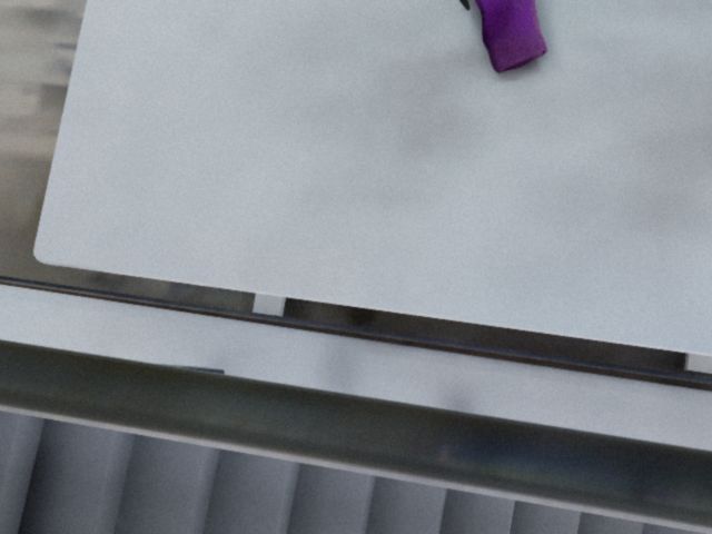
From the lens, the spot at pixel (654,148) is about 106cm away.
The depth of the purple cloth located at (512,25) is 109cm.
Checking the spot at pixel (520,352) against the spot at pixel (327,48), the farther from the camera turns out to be the spot at pixel (520,352).
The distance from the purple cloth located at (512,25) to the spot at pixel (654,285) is 39cm.
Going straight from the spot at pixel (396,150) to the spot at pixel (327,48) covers 18cm.
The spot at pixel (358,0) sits 117cm from the camera.
